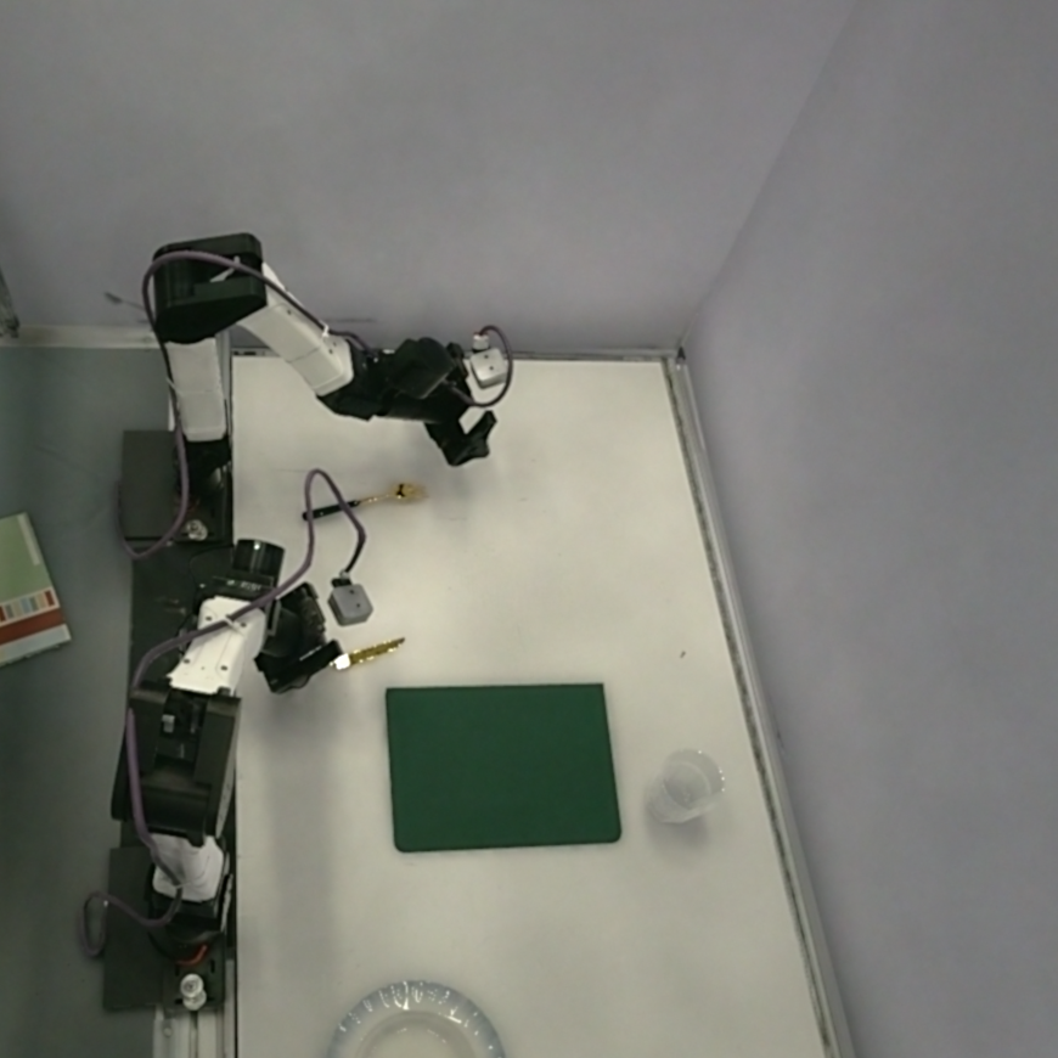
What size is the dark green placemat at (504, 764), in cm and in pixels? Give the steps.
Physical size ≈ 30.0 cm
Edges: (389, 770), (613, 760)
Size in pixels = √((613 - 389)² + (770 - 760)²) = 224 px
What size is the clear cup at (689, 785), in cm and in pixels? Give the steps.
Physical size ≈ 10.9 cm
Edges: (664, 822), (709, 756)
Size in pixels = √((709 - 664)² + (822 - 756)²) = 80 px
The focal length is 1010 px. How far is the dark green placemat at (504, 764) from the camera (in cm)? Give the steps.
Depth = focal length · physical size / size in pixels = 1010 · 30.0 / 224 = 135.3 cm
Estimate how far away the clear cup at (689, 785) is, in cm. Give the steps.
Depth = focal length · physical size / size in pixels = 1010 · 10.9 / 80 = 137.6 cm
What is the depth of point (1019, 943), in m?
0.966
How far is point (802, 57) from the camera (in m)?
1.257
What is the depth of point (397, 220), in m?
1.430
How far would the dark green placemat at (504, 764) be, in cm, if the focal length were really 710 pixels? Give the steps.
Depth = focal length · physical size / size in pixels = 710 · 30.0 / 224 = 95.1 cm
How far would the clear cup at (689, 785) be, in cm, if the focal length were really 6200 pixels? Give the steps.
Depth = focal length · physical size / size in pixels = 6200 · 10.9 / 80 = 844.8 cm
